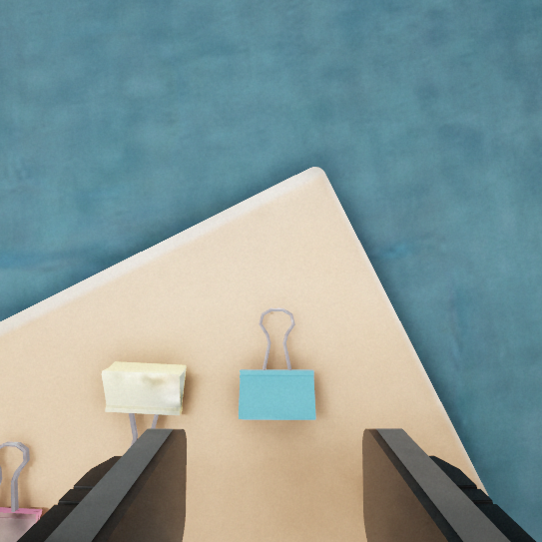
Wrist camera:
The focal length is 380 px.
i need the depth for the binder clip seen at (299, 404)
Roughly 0.125 metres

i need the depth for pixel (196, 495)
Roughly 0.133 metres

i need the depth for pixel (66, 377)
Roughly 0.135 metres

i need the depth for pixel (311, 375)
Roughly 0.130 metres

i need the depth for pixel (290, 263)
Roughly 0.137 metres

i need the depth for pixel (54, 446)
Roughly 0.134 metres

